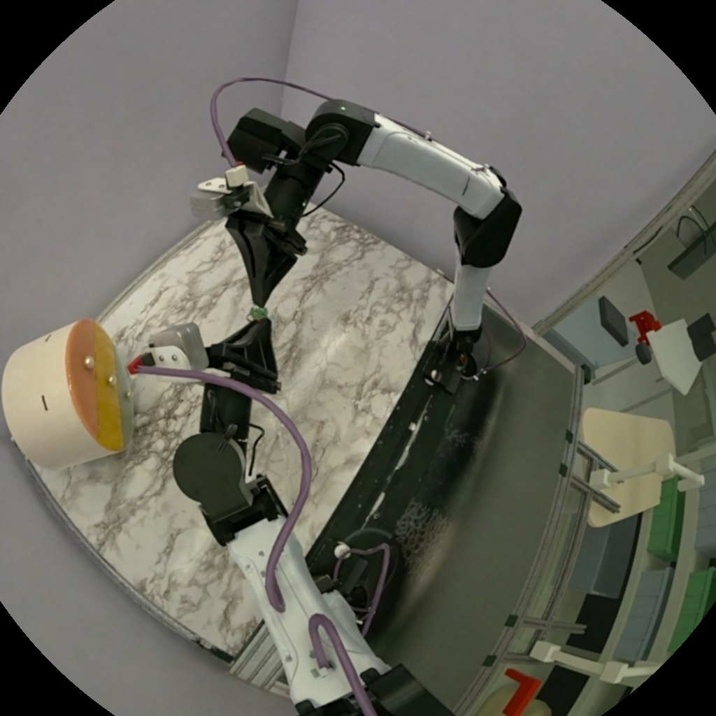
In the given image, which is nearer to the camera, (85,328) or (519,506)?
(85,328)

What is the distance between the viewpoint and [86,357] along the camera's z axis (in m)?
0.32

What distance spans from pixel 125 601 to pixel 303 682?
578 millimetres

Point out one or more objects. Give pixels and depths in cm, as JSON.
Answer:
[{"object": "cylinder", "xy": [80, 364], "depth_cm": 31.0}]

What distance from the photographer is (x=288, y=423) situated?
0.608 feet

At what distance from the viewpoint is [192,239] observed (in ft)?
2.41

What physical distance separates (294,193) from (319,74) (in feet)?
2.12

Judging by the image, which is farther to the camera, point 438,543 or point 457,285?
point 438,543

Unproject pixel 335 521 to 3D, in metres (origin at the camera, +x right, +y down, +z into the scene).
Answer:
(-0.044, 0.313, 0.512)

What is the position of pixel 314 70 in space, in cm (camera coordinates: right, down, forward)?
(-11.9, -79.2, 54.5)

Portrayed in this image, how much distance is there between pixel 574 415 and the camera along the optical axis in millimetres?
773

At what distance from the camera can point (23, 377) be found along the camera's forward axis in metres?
0.24

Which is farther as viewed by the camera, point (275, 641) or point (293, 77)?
point (293, 77)

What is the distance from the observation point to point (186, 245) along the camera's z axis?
0.72m

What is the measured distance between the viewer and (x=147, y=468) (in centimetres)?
46.1

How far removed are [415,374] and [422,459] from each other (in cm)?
20.0

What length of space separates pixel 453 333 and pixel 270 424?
0.41 meters

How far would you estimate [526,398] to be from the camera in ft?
2.45
